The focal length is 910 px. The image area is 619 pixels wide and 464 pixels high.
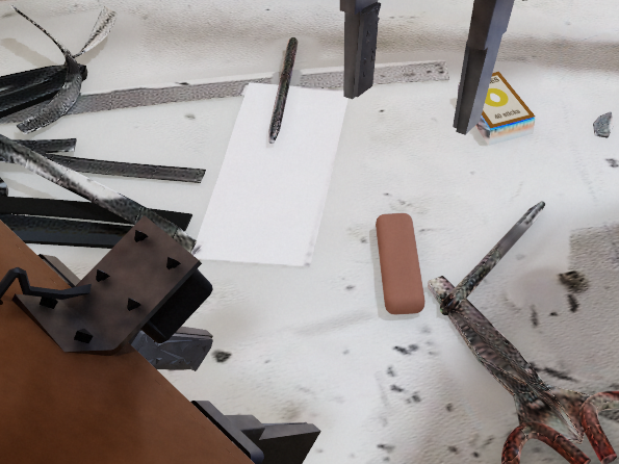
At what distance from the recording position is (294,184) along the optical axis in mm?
627

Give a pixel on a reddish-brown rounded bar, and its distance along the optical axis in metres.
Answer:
(405, 292), 0.535 metres

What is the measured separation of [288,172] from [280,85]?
9.1 cm

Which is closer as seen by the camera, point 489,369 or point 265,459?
point 265,459

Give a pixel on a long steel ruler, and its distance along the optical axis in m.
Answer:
[203,89], 0.712 m

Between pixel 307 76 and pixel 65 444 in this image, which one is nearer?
pixel 65 444

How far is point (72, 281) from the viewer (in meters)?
0.304

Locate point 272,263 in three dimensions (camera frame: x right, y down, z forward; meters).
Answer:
(-0.023, 0.020, 0.575)

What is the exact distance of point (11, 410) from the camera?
0.203 meters

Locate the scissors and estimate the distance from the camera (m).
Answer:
(538,416), 0.482 m

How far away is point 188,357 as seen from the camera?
1.153ft

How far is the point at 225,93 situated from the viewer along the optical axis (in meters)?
0.707

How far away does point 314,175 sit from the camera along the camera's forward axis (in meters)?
0.633

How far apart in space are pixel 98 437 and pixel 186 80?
1.767 feet

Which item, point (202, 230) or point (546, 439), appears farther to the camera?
point (202, 230)

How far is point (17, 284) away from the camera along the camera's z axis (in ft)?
0.886

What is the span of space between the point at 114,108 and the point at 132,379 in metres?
0.480

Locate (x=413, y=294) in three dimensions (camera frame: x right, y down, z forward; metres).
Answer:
(0.061, 0.037, 0.533)

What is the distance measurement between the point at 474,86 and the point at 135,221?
0.976 ft

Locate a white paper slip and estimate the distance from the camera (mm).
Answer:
[267, 217], 605 mm

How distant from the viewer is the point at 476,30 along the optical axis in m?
0.349
